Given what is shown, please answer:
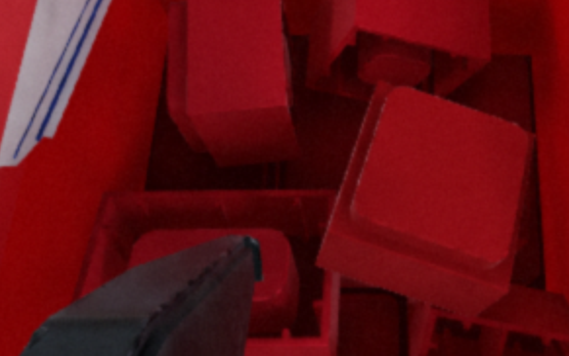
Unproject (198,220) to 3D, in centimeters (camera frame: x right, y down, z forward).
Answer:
(-1.7, 0.8, 14.8)

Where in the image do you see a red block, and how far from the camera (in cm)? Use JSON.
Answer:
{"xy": [419, 208], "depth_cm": 10.8}

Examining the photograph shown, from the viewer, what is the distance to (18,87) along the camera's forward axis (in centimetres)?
10.8

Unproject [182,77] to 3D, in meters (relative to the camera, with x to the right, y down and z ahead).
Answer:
(-0.020, -0.020, 0.137)

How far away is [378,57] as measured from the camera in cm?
13.9

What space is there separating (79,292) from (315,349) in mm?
44

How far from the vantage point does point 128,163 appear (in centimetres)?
15.8

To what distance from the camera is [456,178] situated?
11.0 centimetres

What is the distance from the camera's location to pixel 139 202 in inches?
5.56

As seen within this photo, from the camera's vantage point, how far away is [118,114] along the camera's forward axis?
150 mm

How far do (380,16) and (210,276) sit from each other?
8.4 centimetres

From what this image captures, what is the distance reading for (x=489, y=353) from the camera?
13.5 cm

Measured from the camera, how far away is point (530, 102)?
0.162 metres
